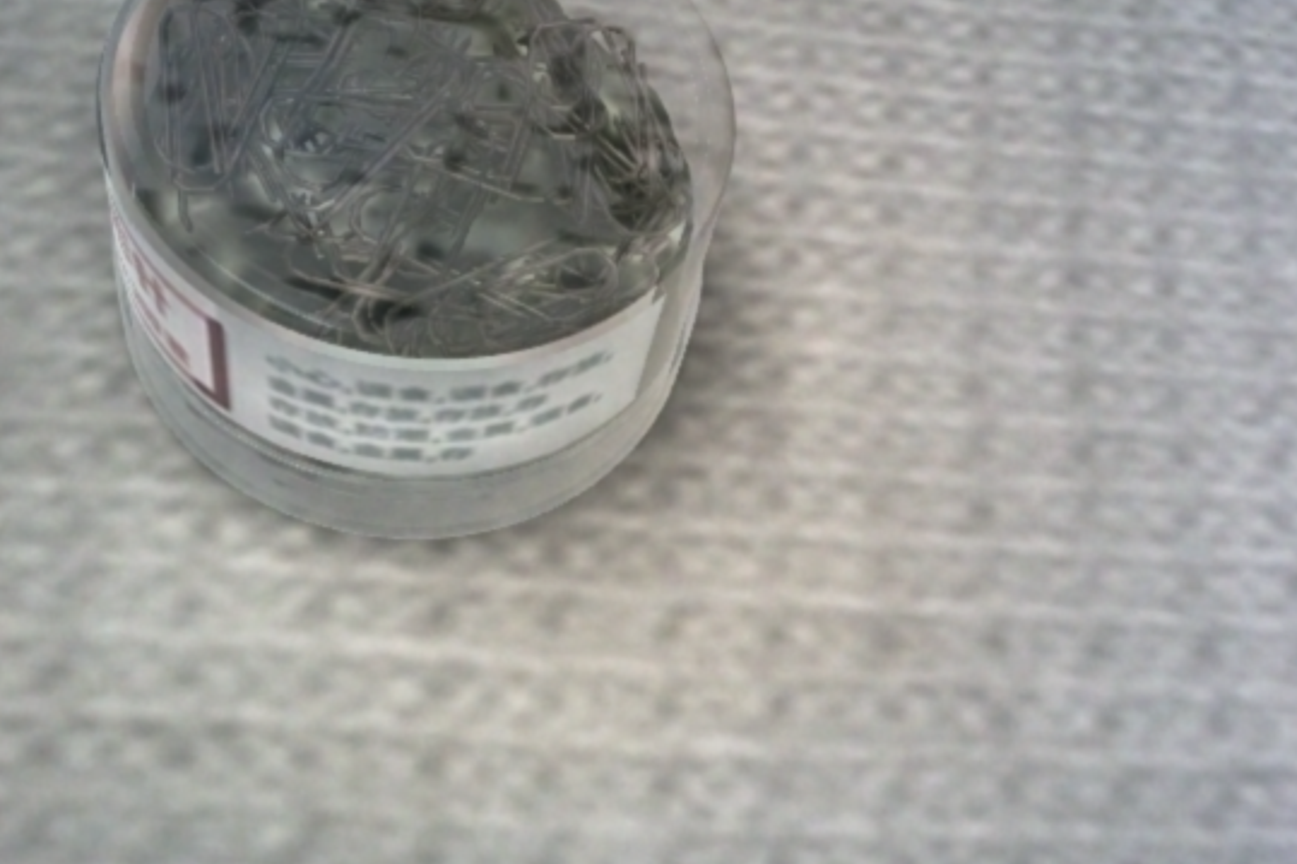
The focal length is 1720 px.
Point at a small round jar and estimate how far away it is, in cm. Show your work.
Pixel: (306, 174)
Edges: (105, 182), (726, 182)
Span in pixels = 726 - 105 = 621 px
Actual span ≈ 5.5 cm
Depth = focal length · actual span / span in pixels = 1720 · 5.5 / 621 = 15.2 cm
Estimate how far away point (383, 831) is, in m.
0.159
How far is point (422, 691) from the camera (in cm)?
16.7
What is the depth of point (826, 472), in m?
0.187
